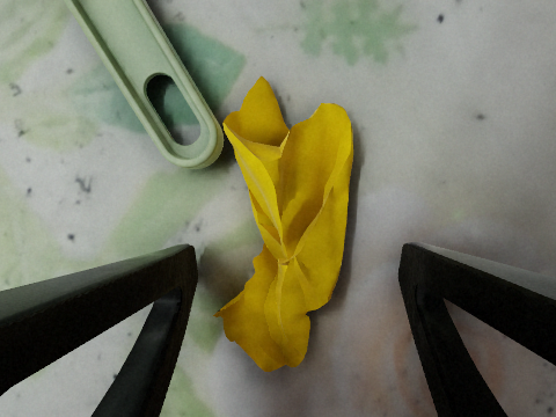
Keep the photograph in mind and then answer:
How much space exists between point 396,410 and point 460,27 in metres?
0.123

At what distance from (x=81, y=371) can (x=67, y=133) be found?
0.076m

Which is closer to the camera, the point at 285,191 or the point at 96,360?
the point at 285,191

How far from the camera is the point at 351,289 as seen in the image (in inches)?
3.55

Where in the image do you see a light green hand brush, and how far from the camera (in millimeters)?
[132,22], 85 millimeters

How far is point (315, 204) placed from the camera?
82 mm

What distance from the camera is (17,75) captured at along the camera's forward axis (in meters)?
0.093

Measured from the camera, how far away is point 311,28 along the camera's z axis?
0.283ft

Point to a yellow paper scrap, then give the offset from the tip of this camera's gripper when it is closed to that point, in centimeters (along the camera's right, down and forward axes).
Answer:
[301,191], offset (0.1, -2.1, -0.7)

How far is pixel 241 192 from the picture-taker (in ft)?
0.298

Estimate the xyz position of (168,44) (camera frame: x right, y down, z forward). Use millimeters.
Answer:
(-30, -45, 82)

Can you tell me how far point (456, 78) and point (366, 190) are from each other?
44 mm

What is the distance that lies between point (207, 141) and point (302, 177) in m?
0.030

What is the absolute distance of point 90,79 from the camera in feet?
0.302

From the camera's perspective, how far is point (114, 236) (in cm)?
9.5

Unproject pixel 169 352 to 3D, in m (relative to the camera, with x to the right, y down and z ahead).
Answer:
(-0.025, 0.033, 0.068)

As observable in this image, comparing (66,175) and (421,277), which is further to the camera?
(66,175)

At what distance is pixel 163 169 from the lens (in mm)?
92
